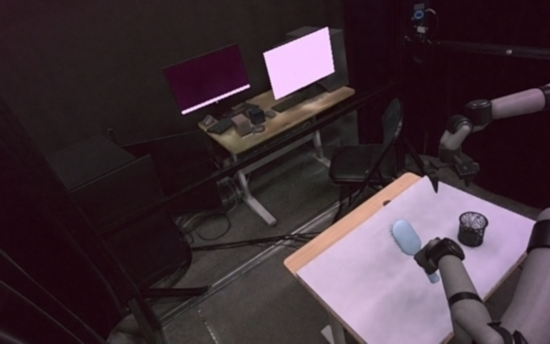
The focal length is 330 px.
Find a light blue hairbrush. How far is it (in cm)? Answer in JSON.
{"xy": [401, 226], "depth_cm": 104.1}
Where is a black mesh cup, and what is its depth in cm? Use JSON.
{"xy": [475, 239], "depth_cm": 118.8}
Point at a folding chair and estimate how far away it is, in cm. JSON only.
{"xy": [354, 160], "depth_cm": 216.2}
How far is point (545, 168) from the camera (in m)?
1.829
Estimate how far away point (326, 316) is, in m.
1.788
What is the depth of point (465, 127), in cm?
91.3
